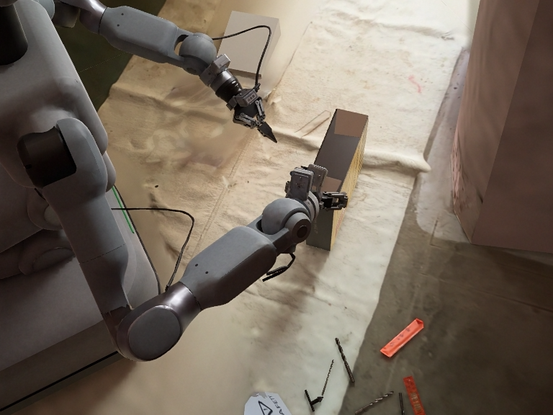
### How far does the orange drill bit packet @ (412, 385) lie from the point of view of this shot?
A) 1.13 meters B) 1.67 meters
B

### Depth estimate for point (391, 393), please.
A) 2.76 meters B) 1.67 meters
B

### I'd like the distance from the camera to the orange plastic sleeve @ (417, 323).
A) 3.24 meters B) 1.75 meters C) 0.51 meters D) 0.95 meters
B

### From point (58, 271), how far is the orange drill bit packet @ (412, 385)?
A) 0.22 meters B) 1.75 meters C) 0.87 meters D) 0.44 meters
C

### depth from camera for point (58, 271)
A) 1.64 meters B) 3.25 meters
A

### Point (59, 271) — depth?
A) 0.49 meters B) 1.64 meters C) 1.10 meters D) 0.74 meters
B

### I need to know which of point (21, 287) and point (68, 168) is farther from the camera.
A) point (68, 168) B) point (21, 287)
B

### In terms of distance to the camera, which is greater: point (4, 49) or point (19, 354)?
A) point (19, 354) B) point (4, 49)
A

